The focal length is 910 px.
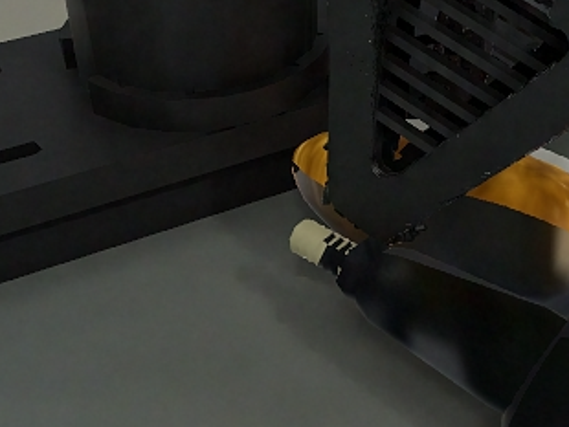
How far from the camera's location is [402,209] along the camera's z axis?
0.173m

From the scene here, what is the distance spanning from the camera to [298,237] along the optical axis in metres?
0.184

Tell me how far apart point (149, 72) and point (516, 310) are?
0.325 ft

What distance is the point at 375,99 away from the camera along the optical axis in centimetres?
16.6

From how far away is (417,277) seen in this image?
16.7 centimetres

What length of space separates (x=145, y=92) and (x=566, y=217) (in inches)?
3.79

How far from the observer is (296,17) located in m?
0.212

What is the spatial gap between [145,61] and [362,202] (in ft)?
0.205

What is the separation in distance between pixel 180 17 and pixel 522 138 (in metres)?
0.082

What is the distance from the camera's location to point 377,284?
0.169 metres

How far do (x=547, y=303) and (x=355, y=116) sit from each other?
0.173ft

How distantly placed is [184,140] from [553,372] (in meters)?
0.100

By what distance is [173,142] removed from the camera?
0.208m

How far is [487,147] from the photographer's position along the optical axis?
156mm

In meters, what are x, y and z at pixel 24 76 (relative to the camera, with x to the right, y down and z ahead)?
(-0.067, -0.035, 0.233)

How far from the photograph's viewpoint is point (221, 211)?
0.755 feet

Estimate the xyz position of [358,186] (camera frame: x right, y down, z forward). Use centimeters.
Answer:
(1.4, -0.5, 17.6)

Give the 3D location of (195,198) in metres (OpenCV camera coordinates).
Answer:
(-0.022, -0.004, 0.224)
